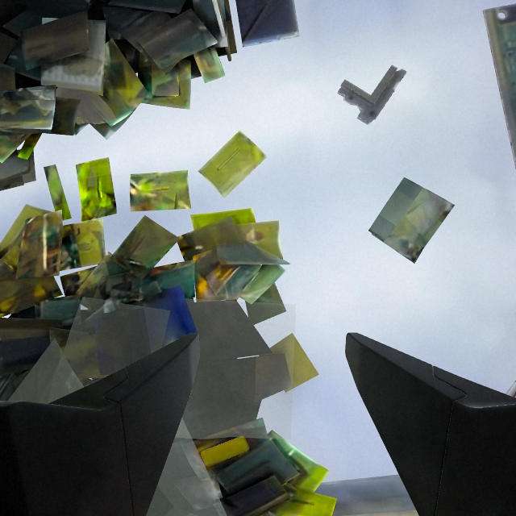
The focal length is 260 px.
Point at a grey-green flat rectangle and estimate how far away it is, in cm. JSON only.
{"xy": [405, 225], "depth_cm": 16.9}
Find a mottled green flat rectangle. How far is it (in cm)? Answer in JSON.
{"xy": [167, 185], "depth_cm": 18.1}
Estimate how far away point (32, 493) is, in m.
0.04
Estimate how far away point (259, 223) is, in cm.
17.1
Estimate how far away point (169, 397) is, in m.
0.08
